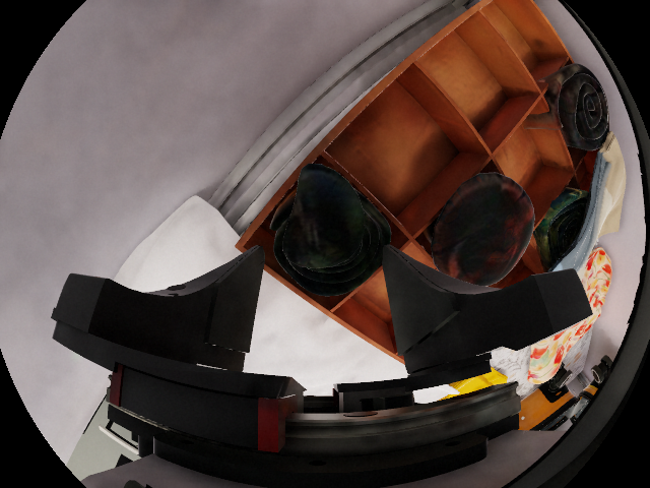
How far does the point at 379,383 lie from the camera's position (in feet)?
0.220

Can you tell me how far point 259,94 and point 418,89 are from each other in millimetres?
111

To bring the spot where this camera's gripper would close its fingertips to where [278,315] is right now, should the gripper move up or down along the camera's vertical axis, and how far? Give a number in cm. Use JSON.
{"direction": "down", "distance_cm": 7.1}

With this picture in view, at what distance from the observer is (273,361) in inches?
9.59

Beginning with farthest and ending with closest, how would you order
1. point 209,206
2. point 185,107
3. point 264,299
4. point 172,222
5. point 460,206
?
point 264,299
point 209,206
point 172,222
point 460,206
point 185,107

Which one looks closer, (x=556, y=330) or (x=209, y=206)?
(x=556, y=330)

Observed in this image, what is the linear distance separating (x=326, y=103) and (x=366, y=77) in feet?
0.152

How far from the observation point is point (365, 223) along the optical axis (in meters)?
0.139

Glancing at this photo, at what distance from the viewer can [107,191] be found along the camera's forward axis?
0.211 feet

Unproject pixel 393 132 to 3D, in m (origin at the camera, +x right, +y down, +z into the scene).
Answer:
(0.054, -0.087, 0.165)

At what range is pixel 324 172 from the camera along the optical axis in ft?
0.378

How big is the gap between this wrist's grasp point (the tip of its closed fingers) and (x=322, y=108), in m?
0.145

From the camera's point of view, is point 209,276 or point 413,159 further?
point 413,159

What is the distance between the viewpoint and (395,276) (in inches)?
4.83

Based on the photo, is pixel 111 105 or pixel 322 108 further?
pixel 322 108

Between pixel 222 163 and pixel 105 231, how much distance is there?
0.121 m

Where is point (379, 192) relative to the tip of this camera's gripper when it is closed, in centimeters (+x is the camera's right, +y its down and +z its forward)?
(4.6, -4.1, 4.3)

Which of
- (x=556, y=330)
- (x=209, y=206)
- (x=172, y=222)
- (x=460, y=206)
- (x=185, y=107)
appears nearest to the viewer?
(x=556, y=330)

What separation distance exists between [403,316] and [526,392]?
66.9 centimetres

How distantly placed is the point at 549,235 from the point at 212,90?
10.72 inches

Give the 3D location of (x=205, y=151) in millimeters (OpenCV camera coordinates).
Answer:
(-78, -60, 131)

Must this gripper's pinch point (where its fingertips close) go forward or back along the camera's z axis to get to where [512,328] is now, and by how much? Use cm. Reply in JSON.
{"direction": "back", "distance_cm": 10.3}

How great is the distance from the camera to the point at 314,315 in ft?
0.747

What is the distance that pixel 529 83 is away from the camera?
105 millimetres

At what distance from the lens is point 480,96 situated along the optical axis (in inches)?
5.74

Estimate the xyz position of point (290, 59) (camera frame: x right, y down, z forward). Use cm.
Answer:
(-2.1, -11.3, 11.2)

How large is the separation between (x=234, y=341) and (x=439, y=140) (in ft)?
0.659
